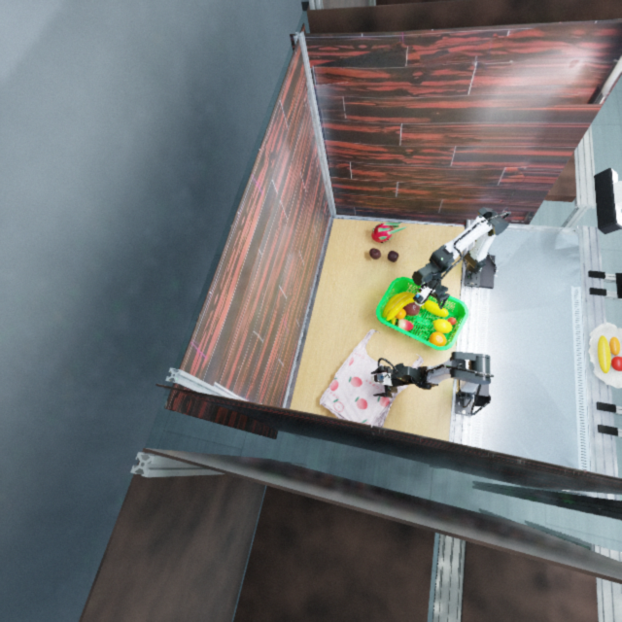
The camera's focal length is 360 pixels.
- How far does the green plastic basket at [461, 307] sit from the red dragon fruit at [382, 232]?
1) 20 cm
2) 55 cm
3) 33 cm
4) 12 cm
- 2
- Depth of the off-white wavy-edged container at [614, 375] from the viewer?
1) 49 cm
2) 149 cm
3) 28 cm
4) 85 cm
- 2
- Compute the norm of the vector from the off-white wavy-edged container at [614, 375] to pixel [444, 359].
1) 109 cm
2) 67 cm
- 2
